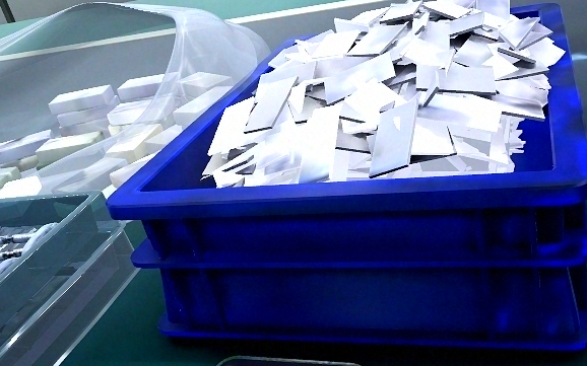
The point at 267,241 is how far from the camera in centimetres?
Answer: 31.4 cm.
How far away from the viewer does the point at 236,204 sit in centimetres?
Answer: 29.3 cm.
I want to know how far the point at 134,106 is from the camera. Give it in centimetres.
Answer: 63.6 cm.
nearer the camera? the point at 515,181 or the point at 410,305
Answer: The point at 515,181.
